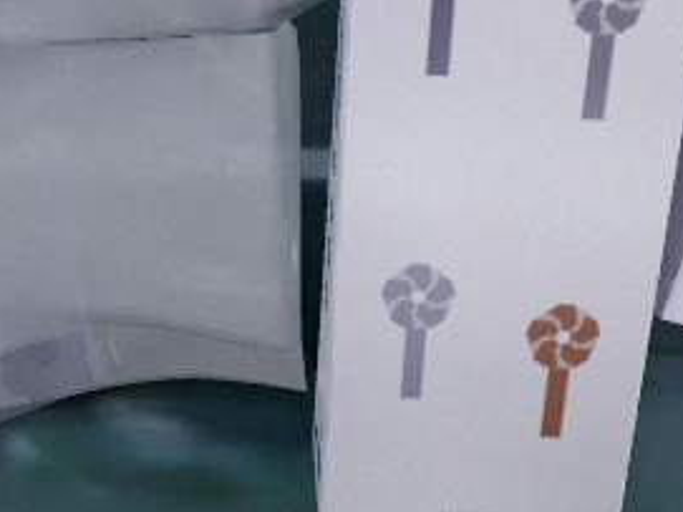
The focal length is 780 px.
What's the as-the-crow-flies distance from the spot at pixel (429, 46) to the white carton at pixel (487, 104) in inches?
Roughly 0.7 inches
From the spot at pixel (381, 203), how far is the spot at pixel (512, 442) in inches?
Roughly 2.5 inches
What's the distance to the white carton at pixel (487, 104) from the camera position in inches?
Roughly 6.9 inches
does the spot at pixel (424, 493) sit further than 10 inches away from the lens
No
